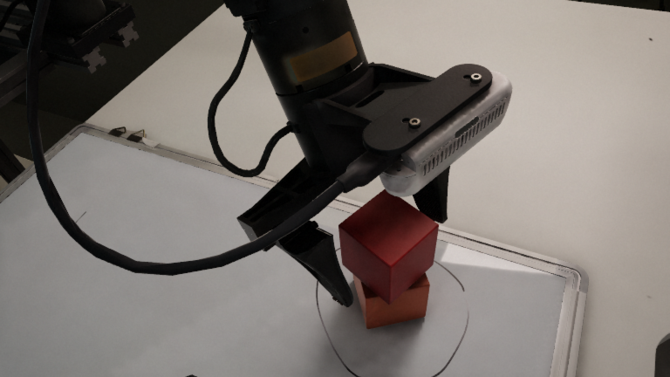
Input: Measured from the camera, is the red cube at [385, 243] farther than the orange cube at [415, 310]? Return JSON.
Output: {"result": false}
Input: How far does the spot at [353, 89] lie from the point of view of this shot, in centimetres? Return JSON.
Output: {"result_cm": 25.7}
Input: how far is it the red cube at [385, 243] to the orange cube at [415, 310]
(Unit: centimetres) Return JSON.
Output: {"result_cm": 8.7}
Input: Is it the spot at [536, 302] or the spot at [161, 154] that's closer to the camera? Return JSON.
Output: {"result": "spot at [536, 302]"}
Input: Does the spot at [523, 196] sit beyond the 90 cm mark from the camera? Return JSON.
Output: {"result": false}
Input: In this picture, how far from the camera is the spot at [399, 271], in centimetres? Return JSON.
Output: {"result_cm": 31.7}
